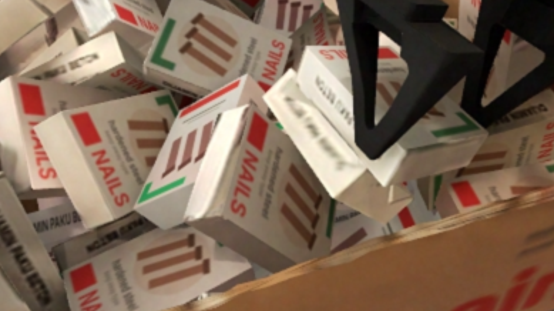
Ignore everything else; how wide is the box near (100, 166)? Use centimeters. About 5.8 centimeters
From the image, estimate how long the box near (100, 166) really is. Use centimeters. About 8.3 centimeters
